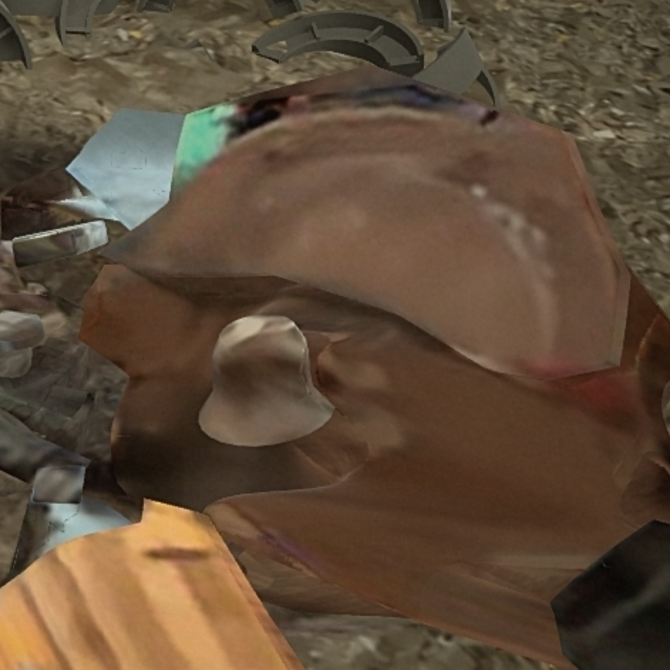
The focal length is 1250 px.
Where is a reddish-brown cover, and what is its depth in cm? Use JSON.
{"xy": [337, 258], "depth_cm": 57.4}
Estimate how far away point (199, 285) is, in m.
0.64
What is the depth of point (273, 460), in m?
0.61
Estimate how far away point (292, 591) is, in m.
0.58
